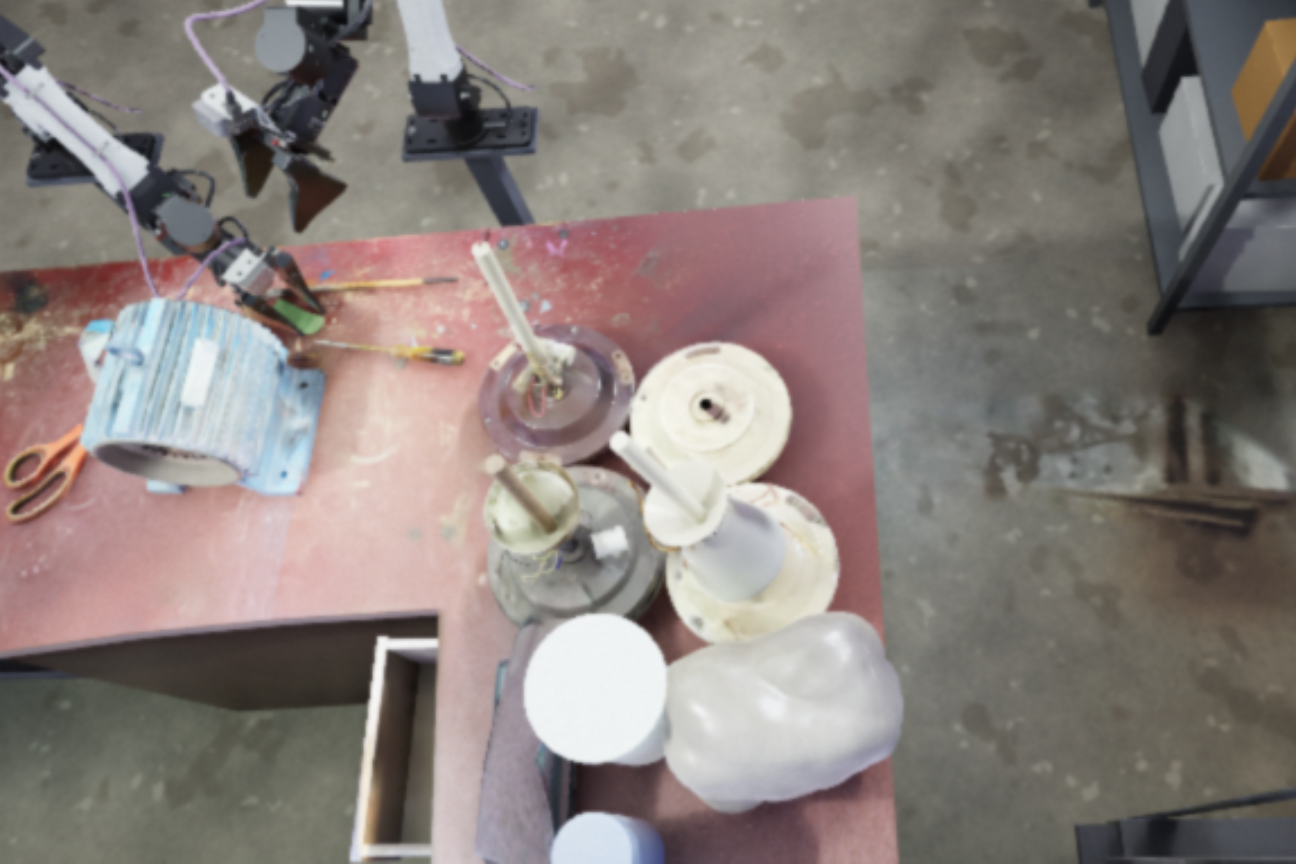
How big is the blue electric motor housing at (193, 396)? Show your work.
Physical span: about 27.9 cm
Endpoints: (94, 394), (322, 399)
Span in the image = sqrt((322 - 94)^2 + (399 - 394)^2) = 228 px
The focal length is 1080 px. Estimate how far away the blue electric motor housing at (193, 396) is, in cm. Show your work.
Depth = focal length * physical span / span in the image = 1080 * 27.9 / 228 = 132.2 cm
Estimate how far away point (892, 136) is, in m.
2.854
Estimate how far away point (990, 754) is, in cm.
221.8
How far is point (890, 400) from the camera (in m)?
2.553
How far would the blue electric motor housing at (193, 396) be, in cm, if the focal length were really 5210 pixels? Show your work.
Depth = focal length * physical span / span in the image = 5210 * 27.9 / 228 = 637.5 cm
